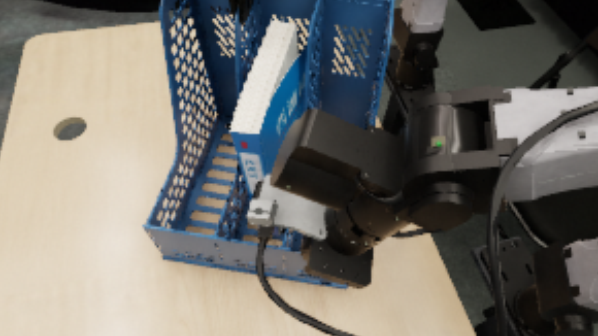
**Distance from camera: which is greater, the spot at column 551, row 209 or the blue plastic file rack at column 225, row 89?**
spot at column 551, row 209

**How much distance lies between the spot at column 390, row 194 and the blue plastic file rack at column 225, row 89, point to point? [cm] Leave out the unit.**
42.6

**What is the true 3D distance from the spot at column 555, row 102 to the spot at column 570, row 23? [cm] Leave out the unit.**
176.4

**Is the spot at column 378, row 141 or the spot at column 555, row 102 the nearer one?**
spot at column 555, row 102

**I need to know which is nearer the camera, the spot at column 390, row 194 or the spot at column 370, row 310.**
spot at column 390, row 194

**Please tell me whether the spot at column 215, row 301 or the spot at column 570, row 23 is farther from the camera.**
spot at column 570, row 23

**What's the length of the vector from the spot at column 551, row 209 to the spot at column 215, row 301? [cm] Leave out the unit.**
67.1

